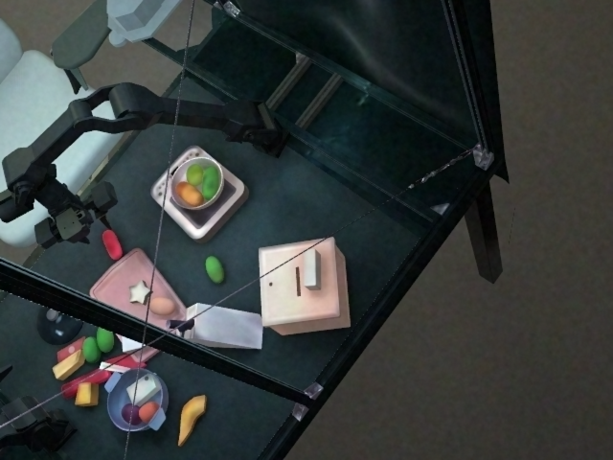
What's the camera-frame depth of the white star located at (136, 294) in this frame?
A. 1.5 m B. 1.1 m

A

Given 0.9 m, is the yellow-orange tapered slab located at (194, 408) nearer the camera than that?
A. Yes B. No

B

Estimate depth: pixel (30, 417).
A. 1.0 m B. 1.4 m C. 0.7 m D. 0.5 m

B

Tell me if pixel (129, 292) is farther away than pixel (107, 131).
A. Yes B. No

A

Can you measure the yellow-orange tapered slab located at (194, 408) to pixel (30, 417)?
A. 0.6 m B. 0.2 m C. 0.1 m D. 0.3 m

D

